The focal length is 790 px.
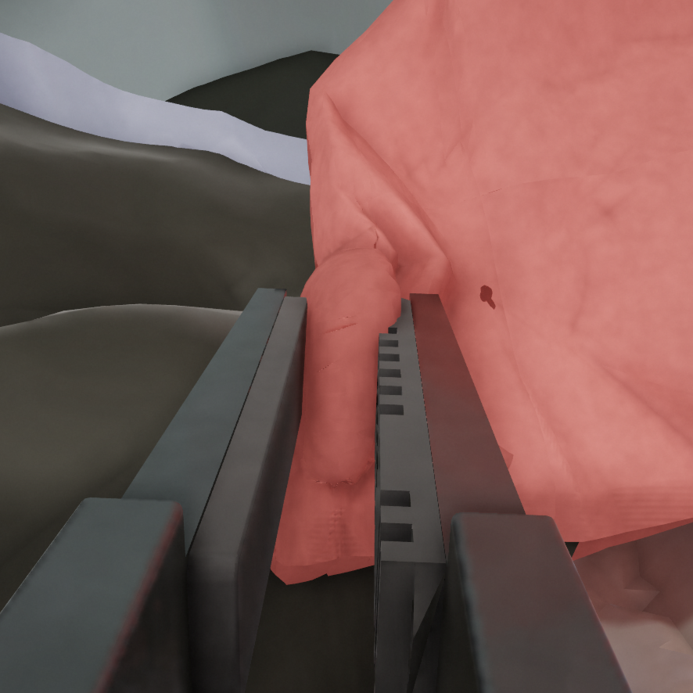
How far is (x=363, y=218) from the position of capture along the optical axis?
102mm

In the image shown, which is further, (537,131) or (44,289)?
(44,289)

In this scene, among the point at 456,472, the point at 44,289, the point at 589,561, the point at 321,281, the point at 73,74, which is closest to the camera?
the point at 456,472

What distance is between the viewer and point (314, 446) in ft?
0.288

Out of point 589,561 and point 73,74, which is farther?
point 73,74

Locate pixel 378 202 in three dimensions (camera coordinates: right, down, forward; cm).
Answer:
(0.4, -1.9, 10.5)

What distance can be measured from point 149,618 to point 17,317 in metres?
0.101

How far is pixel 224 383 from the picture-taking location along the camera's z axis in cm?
7.0

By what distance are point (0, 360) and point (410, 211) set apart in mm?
57

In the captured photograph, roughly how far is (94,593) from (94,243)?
0.116 metres

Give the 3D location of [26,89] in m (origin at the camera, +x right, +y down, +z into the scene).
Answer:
(-0.082, -0.065, 0.200)

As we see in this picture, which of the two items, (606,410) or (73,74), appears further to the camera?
(73,74)

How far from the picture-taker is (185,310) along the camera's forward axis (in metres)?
0.127

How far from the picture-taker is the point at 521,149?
0.358 ft

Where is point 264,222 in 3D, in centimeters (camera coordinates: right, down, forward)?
(-1.8, -2.8, 17.5)

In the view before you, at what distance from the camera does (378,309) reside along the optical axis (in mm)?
85

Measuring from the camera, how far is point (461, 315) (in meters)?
0.109

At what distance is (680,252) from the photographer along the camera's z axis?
0.107 m

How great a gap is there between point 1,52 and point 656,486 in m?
0.186

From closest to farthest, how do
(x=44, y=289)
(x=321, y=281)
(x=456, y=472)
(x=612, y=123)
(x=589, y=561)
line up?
(x=456, y=472) < (x=321, y=281) < (x=612, y=123) < (x=44, y=289) < (x=589, y=561)

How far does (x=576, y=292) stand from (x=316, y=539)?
5.1cm

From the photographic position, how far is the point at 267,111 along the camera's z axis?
330mm

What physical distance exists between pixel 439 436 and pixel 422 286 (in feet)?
0.132
